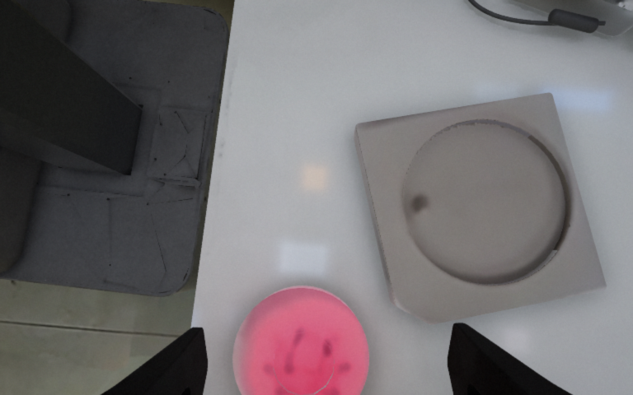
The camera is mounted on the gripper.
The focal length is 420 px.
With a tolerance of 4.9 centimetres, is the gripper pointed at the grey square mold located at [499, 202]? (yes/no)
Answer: no
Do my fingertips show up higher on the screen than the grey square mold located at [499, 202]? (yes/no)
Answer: no
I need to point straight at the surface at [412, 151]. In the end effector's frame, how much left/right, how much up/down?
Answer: 3.3 centimetres to the right, 3.2 centimetres up
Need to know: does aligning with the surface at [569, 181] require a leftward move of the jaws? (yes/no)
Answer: no
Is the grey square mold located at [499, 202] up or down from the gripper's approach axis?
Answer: up
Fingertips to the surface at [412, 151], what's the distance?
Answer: approx. 8.2 centimetres
